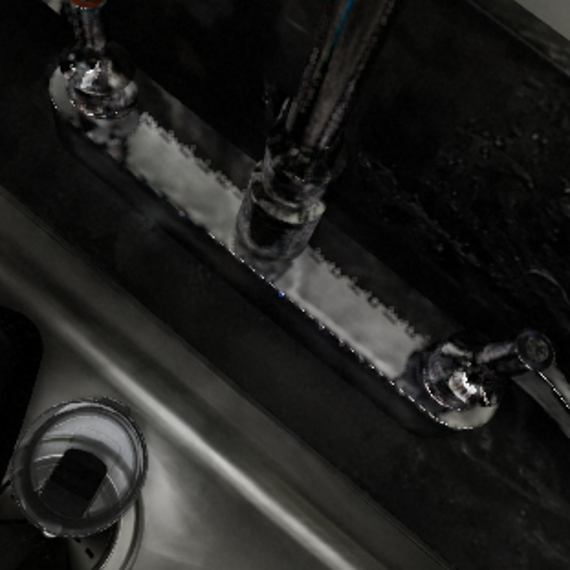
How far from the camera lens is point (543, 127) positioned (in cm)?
15.5

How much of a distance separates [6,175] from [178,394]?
0.176 meters

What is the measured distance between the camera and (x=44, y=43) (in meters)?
0.221

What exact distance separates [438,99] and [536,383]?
111mm

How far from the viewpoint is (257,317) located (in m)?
0.189

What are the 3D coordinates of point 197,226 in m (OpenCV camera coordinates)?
(-0.040, -0.023, 0.174)

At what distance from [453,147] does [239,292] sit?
0.109 metres

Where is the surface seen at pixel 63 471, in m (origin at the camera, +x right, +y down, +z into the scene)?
(-0.155, 0.131, 0.249)

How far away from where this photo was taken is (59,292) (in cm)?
29.3

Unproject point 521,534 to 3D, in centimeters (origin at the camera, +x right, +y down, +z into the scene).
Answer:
(10.4, 11.5, 18.0)

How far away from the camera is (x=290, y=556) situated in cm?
27.2

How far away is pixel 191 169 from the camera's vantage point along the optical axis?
0.610ft

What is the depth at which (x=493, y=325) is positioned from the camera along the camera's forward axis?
22.4 cm

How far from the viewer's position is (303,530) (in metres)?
0.279

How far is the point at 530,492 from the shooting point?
0.190m
